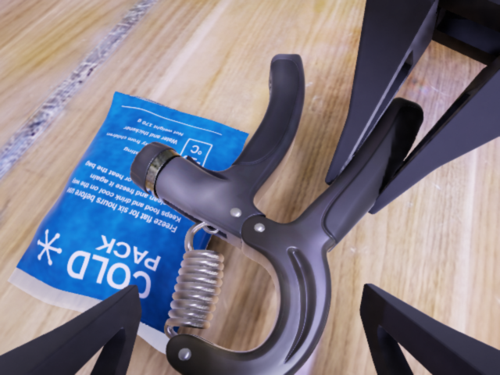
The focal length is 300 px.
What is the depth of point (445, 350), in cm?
6.7
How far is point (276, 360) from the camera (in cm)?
9.6
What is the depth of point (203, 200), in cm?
11.9
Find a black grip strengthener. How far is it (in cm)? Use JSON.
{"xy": [310, 298], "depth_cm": 10.4}
